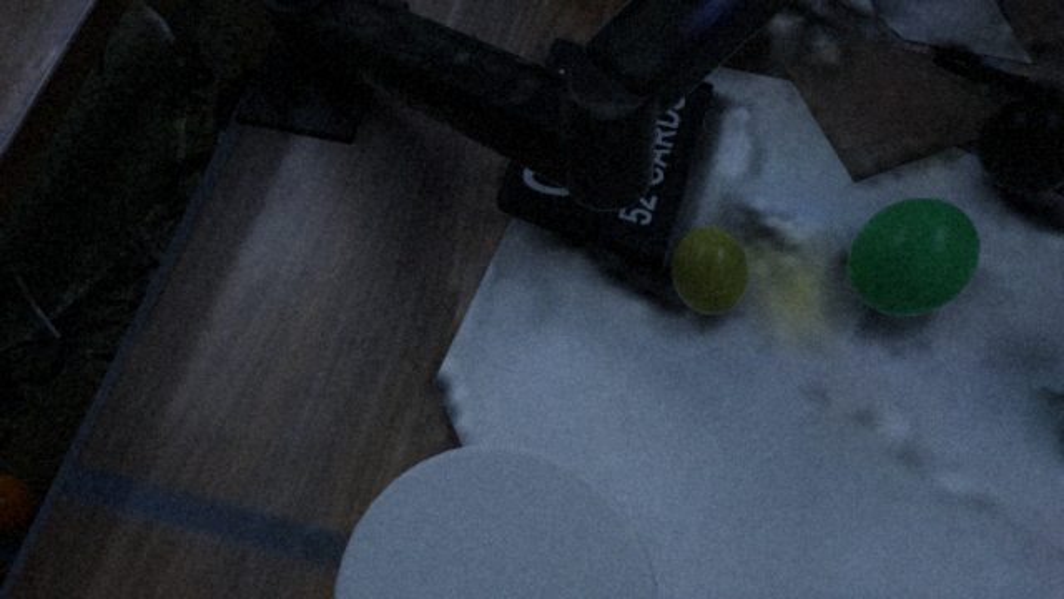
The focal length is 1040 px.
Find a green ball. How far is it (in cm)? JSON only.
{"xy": [936, 247], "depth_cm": 54.5}
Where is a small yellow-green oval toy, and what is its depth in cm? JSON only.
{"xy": [722, 277], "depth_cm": 56.4}
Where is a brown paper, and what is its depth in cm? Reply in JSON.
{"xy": [890, 103], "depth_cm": 65.4}
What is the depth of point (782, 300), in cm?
60.1
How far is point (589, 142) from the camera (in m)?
0.48
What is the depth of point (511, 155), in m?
0.55
